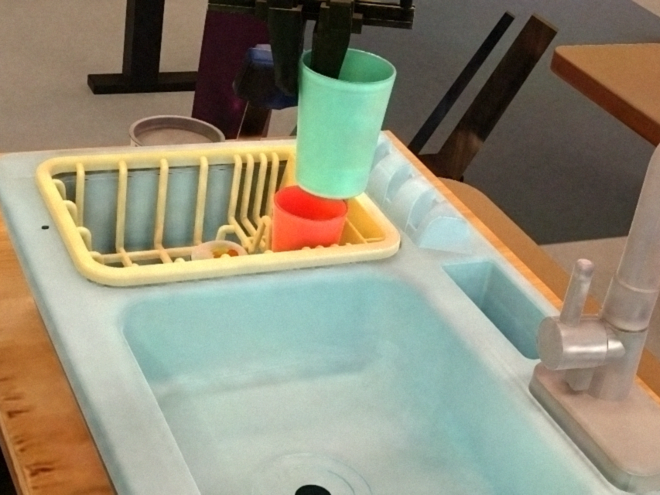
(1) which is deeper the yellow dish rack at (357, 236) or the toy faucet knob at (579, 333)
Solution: yellow dish rack
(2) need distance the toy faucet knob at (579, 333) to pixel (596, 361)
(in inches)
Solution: 0.7
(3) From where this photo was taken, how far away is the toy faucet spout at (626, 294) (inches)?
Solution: 21.8
